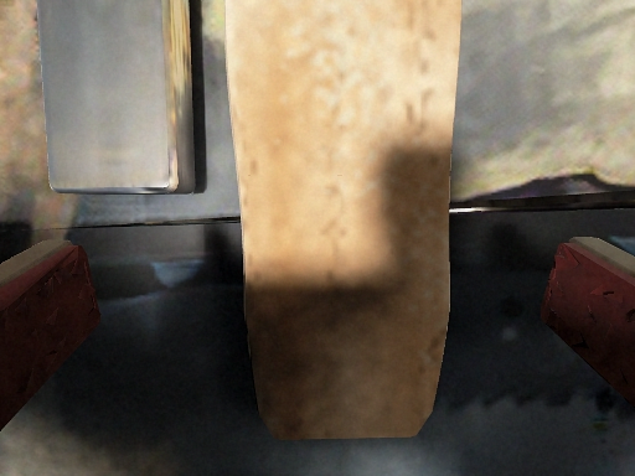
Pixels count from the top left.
Q: How far is the light brown wood slat at (344, 296) from the tool's pointing line, up or down, in the wrist camera image (cm)? Digits only. Positive means up.
A: -2.2
Q: Lateral offset, tool tip to the light brown wood slat at (344, 296) (cm)? Digits only. Positive means right.
A: 0.7
Q: How far left or right of the fingertips is the spot at (532, 469) (cm)? Digits only. Count right as positive.
A: 8.0
Q: Which direction, left or right, aligns the end effector with the spot at (92, 45)?
A: left
Q: In the gripper's frame, what is the left/right and up/down move toward the spot at (386, 460) (cm)? Digits only. Use signs: + is right and up.
A: (2.5, -9.3)
Q: From the camera, how far is the light brown wood slat at (344, 296) (cm)? Digits only.
A: 10.8
Q: How far must the jaws travel forward to reach the level of the spot at (92, 45) (cm)? Digits only.
A: 5.3
